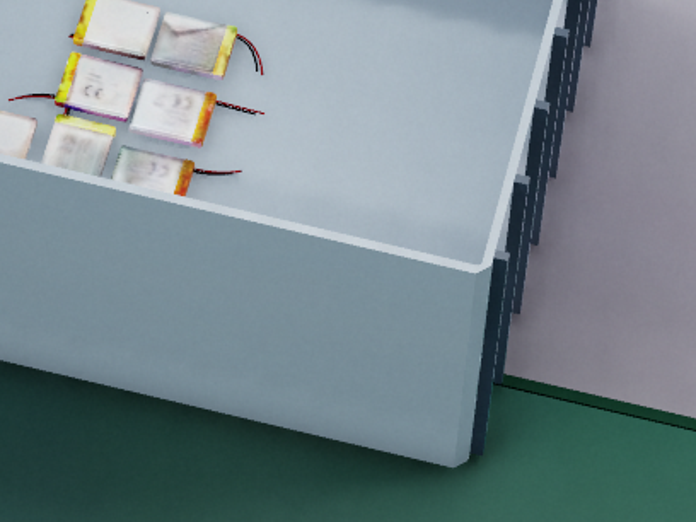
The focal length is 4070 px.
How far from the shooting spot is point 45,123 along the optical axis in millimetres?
1456

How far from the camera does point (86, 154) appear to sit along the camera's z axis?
4.742 feet

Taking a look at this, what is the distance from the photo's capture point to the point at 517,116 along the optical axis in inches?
57.58

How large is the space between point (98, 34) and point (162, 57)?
2.5 cm

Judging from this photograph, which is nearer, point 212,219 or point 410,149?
point 212,219

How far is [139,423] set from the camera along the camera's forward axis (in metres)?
1.405

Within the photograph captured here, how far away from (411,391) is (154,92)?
171 mm

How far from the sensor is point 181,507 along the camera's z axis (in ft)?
4.561

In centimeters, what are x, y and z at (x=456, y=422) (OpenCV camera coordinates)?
(3.6, 5.4, 136.8)

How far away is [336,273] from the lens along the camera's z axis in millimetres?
1299

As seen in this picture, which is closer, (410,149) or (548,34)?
(548,34)

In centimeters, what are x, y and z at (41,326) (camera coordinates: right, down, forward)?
(-10.4, 2.2, 138.4)

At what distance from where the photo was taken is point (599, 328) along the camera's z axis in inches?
56.19

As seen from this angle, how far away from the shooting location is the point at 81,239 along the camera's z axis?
132.2 centimetres

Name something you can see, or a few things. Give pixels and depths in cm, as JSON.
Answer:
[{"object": "white battery", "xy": [98, 84], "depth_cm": 145.9}]

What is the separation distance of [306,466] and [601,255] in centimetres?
13.4
